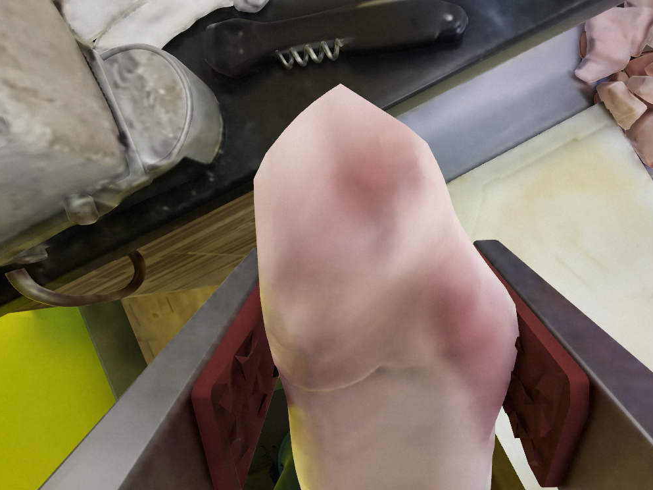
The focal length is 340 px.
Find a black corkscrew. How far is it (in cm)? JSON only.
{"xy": [393, 27], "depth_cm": 16.6}
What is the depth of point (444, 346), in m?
0.041
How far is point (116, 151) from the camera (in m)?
0.152
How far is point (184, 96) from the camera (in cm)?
15.8
